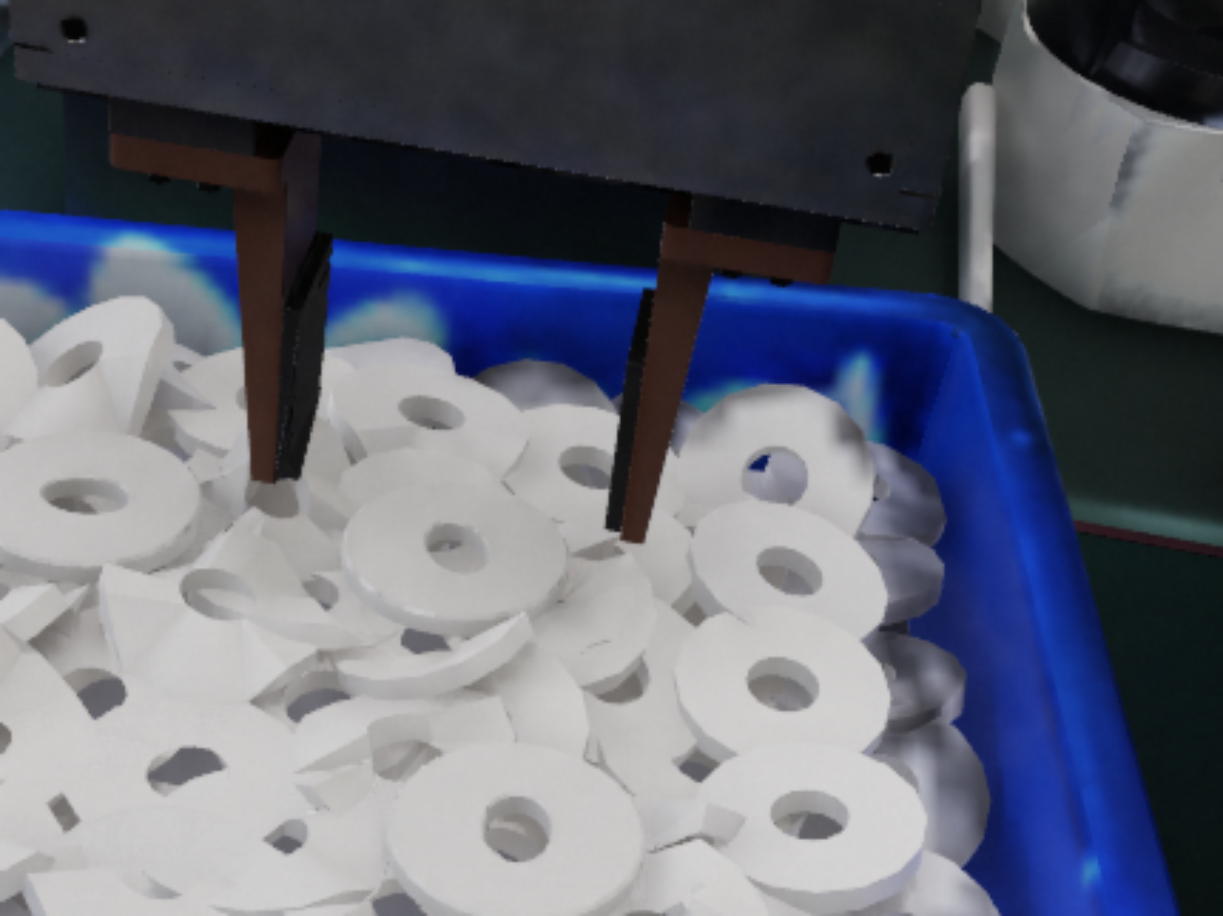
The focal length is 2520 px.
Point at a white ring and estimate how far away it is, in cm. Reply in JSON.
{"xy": [388, 527], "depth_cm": 47.9}
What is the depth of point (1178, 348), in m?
0.684
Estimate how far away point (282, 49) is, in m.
0.381
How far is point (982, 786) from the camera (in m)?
0.470
